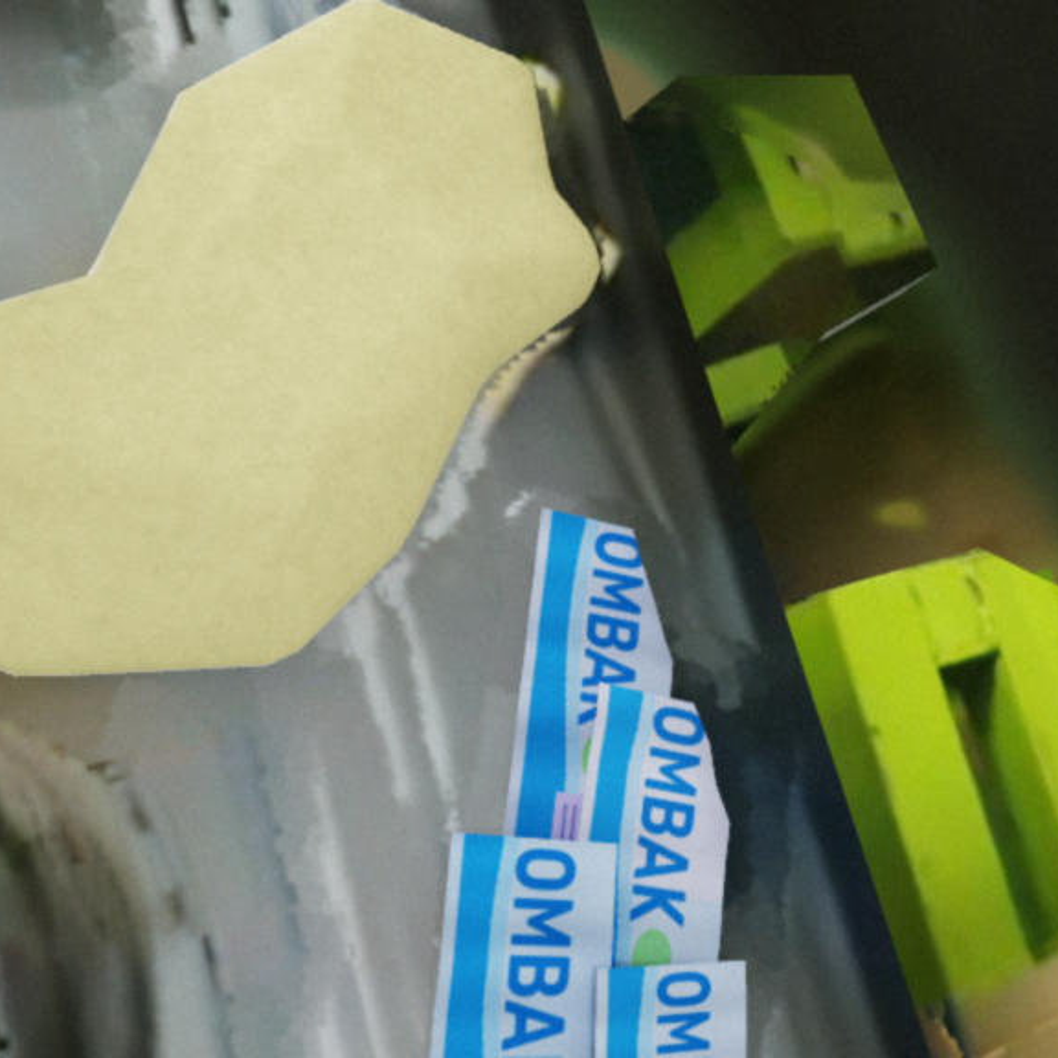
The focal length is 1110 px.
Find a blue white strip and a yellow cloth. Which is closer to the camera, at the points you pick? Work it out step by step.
Blue white strip: at (570, 651), depth ≈ 20.5 cm
Yellow cloth: at (63, 427), depth ≈ 16.7 cm
Comparison: 16.7 < 20.5
Closer to the camera: yellow cloth
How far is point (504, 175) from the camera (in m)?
0.216
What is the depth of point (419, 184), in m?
0.199
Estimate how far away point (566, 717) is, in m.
0.201
